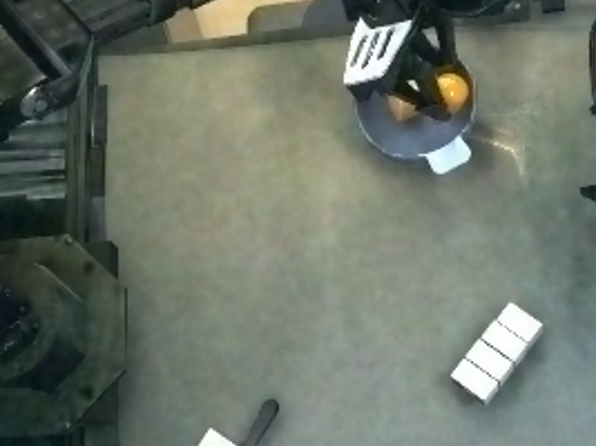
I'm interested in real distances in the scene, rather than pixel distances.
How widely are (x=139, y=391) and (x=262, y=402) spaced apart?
0.418 feet

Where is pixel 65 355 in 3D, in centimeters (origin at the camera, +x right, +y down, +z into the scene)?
(-22.2, 12.6, 112.4)

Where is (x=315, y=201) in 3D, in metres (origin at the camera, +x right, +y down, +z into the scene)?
(0.018, -0.021, 1.211)

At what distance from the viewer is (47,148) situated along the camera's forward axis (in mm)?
1288

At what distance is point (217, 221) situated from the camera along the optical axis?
122.4 cm

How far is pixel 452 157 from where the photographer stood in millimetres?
1143

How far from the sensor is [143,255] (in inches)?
48.34

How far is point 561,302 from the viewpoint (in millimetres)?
1135

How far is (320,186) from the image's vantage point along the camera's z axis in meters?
1.216

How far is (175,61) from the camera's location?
50.79 inches

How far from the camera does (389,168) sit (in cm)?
120.8

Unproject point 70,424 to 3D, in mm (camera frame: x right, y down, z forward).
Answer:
(-221, 196, 1138)

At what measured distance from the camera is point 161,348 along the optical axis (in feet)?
3.914
